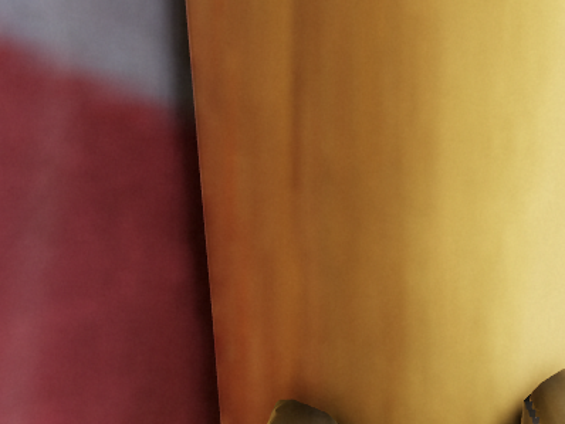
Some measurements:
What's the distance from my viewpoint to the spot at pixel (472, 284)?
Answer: ~0.066 meters.
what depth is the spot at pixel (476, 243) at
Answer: ~0.065 meters.
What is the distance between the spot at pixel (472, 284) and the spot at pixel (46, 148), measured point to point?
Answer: ~0.027 meters.
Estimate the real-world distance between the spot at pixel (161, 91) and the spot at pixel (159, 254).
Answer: ~0.012 meters.
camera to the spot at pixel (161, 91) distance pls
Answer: ~0.075 meters.
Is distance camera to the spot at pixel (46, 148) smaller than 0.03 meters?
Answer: No.
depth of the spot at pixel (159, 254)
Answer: ~0.081 meters.
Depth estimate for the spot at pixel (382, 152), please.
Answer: ~0.063 meters.
